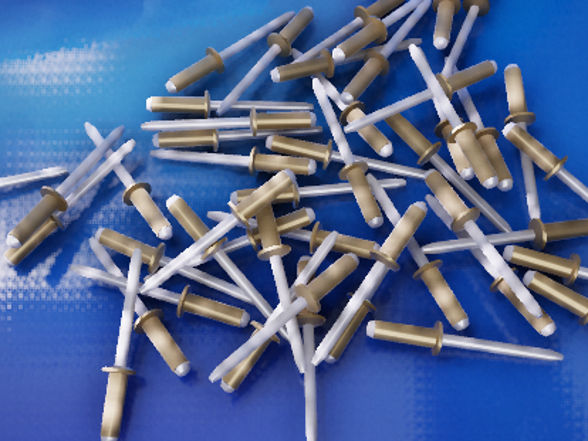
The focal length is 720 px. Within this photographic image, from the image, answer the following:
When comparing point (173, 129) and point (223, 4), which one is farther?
point (223, 4)

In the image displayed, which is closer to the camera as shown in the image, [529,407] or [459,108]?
[529,407]

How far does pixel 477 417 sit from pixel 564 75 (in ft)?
0.300

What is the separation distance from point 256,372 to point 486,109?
0.286 ft

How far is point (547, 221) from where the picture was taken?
0.168 m

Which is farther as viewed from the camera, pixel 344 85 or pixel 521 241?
pixel 344 85

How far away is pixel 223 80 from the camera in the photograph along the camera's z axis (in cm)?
18.9

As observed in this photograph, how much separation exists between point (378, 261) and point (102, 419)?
67 millimetres

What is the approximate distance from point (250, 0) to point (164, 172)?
0.189ft

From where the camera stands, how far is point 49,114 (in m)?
0.187

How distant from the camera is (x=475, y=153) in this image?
0.533 ft

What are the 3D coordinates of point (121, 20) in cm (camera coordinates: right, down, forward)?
(-4.8, -5.5, 19.9)

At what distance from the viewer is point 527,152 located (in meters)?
0.168

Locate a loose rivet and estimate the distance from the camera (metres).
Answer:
[271,145], 0.172 metres

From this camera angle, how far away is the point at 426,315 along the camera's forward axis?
160mm

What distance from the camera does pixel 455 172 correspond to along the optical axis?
170 millimetres

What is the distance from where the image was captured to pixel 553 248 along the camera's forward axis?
0.165m

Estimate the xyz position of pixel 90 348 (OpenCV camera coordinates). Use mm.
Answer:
(-46, 29, 159)
